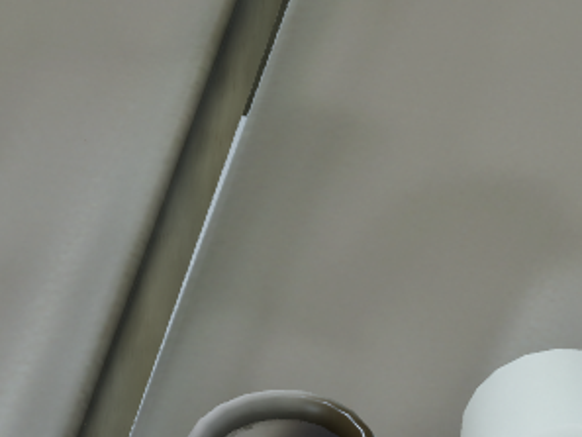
depth of the spot at [332, 230]
In mm, please.
539 millimeters.
Distance of the spot at [439, 59] from the lens? In mm, please.
569 millimeters.
What distance separates the spot at [210, 228] from the camera? In mm, please.
540 millimeters.
Find the depth of the spot at [38, 343]. In mm, please.
526 millimeters.
The spot at [222, 304] is how far from the camera? In mm, please.
527 millimeters.
Estimate how far from the lens the spot at [539, 142] is. In mm, please.
553 millimeters.
